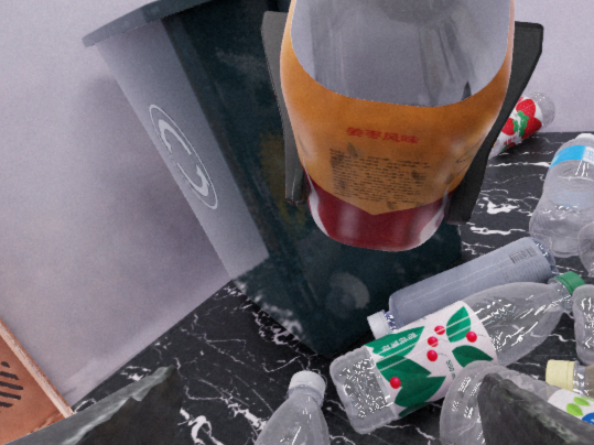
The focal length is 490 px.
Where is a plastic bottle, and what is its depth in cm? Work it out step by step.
Pixel: (378, 98)
Edges: (280, 61), (509, 80)
Size in pixels = sqrt((509 - 280)^2 + (80 - 61)^2) = 230 px
Real size ≈ 6.0 cm
Distance = focal length * real size / size in pixels = 490 * 6.0 / 230 = 12.8 cm
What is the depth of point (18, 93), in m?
0.53
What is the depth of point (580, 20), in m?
0.75
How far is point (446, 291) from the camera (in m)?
0.46
